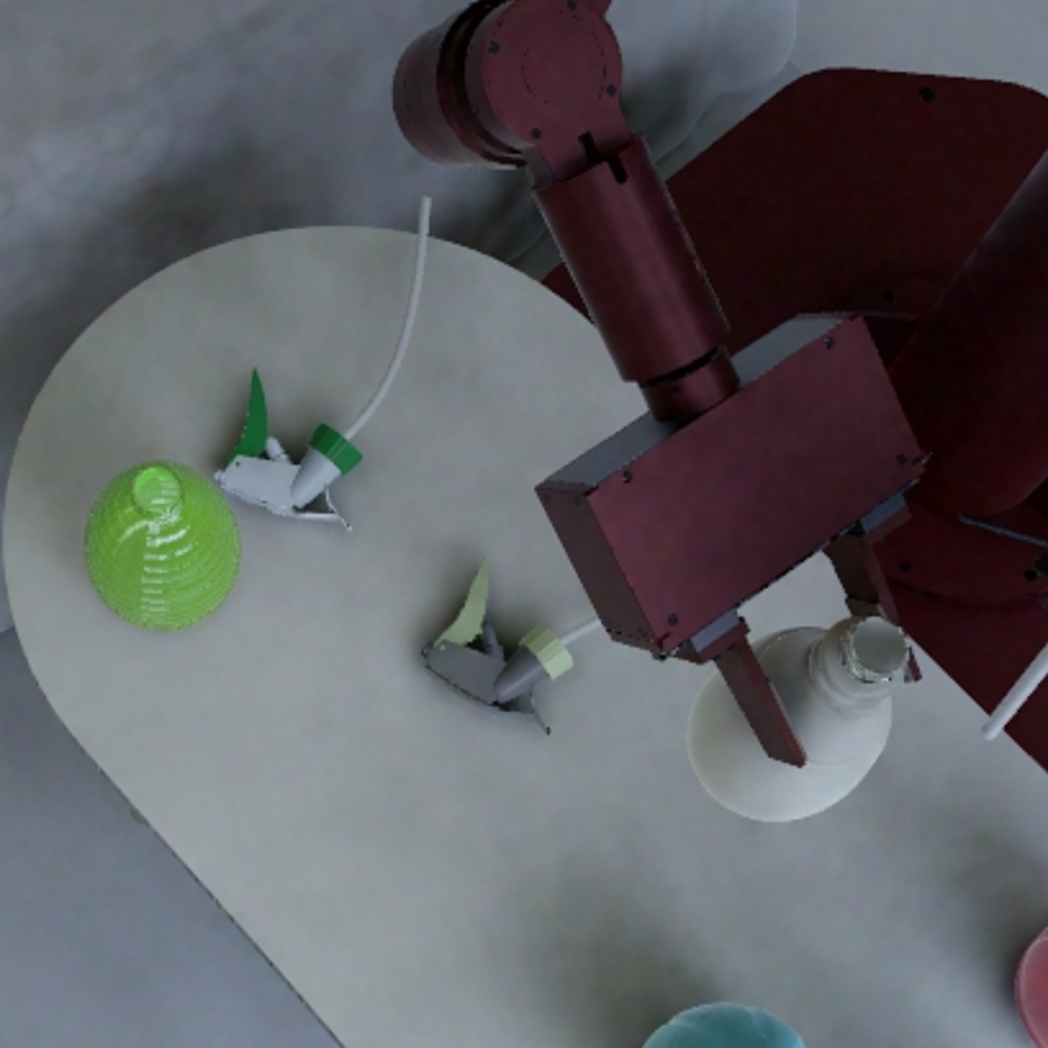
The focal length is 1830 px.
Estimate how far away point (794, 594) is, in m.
1.061
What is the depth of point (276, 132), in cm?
124.2
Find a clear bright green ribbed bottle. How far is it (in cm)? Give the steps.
Pixel: (139, 535)
Edge pixels: (105, 602), (218, 489)
Size in pixels = sqrt((218 - 105)**2 + (602 - 489)**2) = 160 px
Physical size ~ 8.7 cm
Distance from the camera = focal length * physical size / size in pixels = 1830 * 8.7 / 160 = 99.5 cm
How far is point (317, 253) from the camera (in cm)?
111.9
